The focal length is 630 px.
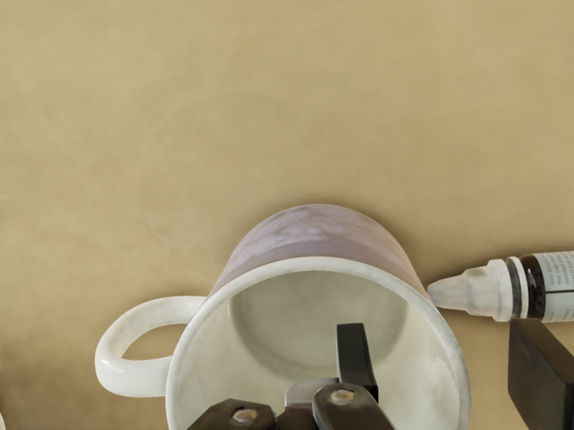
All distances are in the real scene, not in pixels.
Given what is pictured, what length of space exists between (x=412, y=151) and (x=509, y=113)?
1.50 inches

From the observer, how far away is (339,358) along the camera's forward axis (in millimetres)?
143

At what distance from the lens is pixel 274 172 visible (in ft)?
0.798

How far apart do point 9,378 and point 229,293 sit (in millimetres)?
158

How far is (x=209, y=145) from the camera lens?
24.2cm

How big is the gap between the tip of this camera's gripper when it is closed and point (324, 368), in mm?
91

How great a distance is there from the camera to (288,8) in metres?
0.232

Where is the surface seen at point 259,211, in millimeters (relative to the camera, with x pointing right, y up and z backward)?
(-11, 1, -246)

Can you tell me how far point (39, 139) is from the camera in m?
0.245

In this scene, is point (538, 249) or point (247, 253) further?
point (538, 249)

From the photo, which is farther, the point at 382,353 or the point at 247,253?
the point at 382,353

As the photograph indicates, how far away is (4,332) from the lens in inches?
10.29

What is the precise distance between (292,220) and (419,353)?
0.196 feet

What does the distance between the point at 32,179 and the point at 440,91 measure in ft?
0.527

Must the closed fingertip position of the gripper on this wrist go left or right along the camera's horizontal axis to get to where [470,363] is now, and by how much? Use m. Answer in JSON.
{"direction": "right", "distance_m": 0.035}

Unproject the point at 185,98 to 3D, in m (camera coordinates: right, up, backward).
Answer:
(-0.038, 0.044, -0.240)

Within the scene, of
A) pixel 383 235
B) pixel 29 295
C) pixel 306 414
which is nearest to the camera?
pixel 306 414

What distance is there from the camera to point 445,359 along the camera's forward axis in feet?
0.548

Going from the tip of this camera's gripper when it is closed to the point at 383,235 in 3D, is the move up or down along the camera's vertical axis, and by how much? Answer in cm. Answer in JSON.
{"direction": "up", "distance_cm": 2.9}

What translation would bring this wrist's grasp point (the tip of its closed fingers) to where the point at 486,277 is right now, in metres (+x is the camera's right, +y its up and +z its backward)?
(0.033, 0.014, -0.062)

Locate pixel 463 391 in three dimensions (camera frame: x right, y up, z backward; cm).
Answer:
(4.4, -4.4, -15.7)

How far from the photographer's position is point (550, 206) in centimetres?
24.0

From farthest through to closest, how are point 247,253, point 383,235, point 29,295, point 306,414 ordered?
1. point 29,295
2. point 383,235
3. point 247,253
4. point 306,414

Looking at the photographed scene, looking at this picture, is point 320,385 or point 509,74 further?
point 509,74

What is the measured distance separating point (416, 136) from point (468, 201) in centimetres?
3.2

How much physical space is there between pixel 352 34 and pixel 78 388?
0.180 meters

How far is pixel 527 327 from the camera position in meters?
0.154
